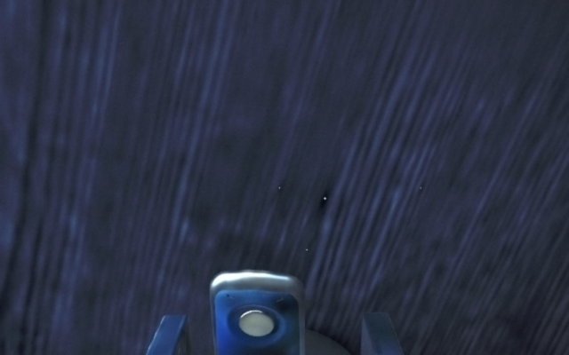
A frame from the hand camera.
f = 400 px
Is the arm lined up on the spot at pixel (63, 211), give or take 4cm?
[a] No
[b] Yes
[a] No
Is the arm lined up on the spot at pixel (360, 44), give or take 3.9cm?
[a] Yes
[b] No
[b] No
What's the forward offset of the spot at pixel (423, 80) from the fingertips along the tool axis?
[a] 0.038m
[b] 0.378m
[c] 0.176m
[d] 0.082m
[a] 0.038m
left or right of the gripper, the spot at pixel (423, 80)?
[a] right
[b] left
[a] right
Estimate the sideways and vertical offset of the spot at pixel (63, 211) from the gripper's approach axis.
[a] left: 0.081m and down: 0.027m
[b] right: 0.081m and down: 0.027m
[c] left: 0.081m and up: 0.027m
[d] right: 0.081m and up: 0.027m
[c] left: 0.081m and up: 0.027m
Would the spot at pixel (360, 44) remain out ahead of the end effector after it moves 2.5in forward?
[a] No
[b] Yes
[a] No
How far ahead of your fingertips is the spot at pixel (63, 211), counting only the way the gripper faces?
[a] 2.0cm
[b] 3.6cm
[b] 3.6cm
